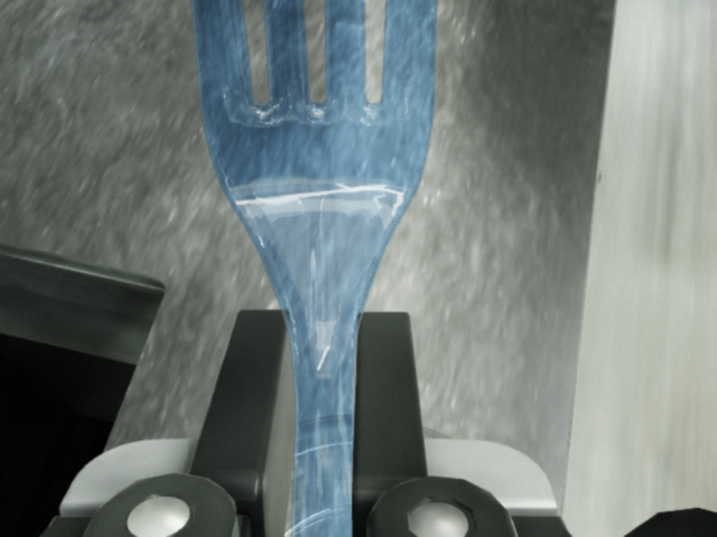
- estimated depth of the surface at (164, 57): 38.0 centimetres
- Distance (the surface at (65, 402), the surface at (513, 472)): 101.4 centimetres
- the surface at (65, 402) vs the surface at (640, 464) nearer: the surface at (65, 402)
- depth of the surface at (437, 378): 30.5 centimetres
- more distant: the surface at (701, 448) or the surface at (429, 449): the surface at (701, 448)
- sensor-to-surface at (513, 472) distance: 7.2 centimetres
